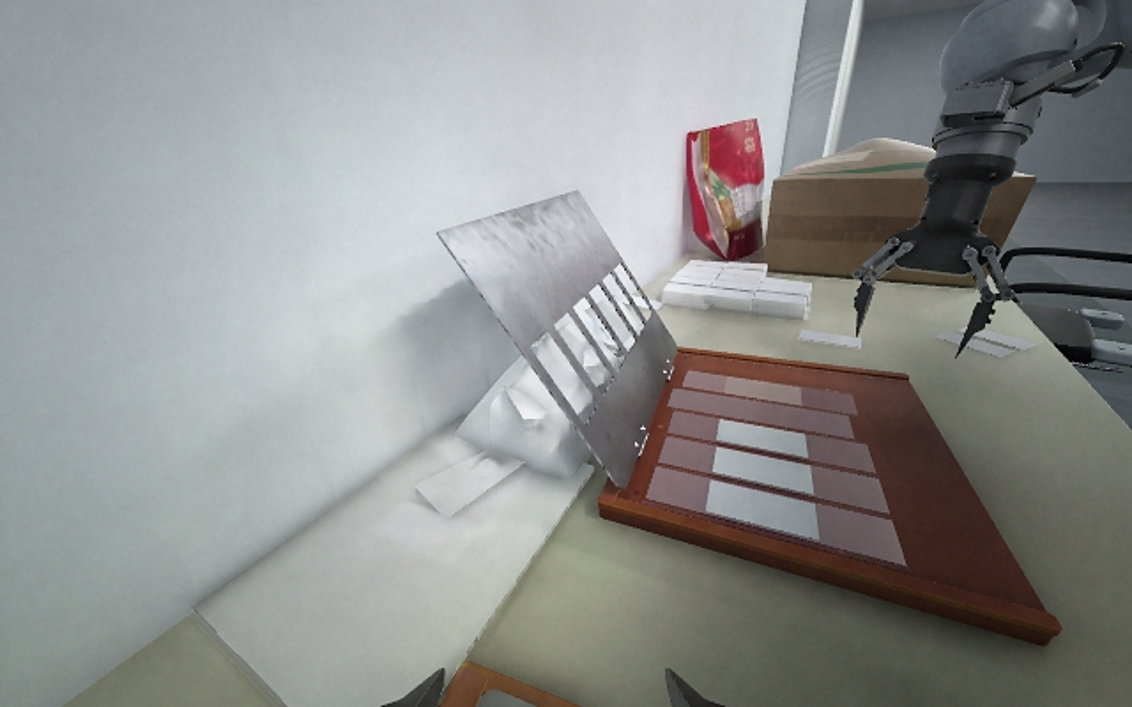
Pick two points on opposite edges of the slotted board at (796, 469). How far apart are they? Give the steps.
Actual size ~ 41.1 cm
Edge pixels: (475, 290), (1046, 610)
Size in pixels = sqrt((1046 - 475)**2 + (610 - 290)**2) = 655 px
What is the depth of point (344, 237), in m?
0.324
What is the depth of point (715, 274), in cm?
81.7
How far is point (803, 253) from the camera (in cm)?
86.9
